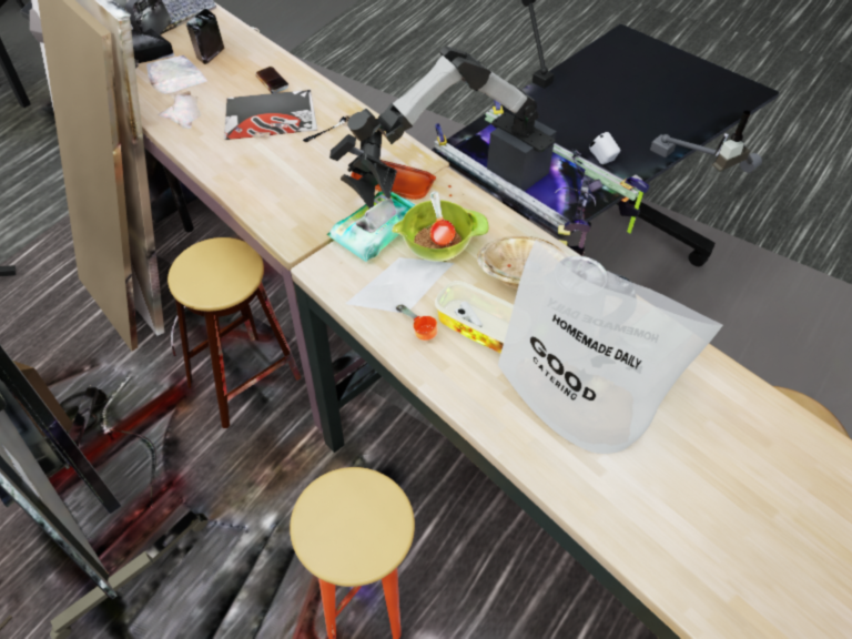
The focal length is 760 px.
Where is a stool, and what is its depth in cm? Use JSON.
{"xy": [234, 264], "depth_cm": 250.4}
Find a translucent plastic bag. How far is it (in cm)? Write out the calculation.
Position in the image: (605, 328)
Edge pixels: (511, 316), (666, 393)
Apparent size = √((666 − 511)² + (393 − 316)²) = 173 px
Actual size ≈ 34.6 cm
Depth = focal length × actual size ÷ apparent size = 760 × 34.6 ÷ 173 = 152.0 cm
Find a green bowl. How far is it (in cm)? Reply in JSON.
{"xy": [457, 217], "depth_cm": 205.4}
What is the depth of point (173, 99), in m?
2.583
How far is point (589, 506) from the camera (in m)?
1.576
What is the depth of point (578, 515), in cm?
156.7
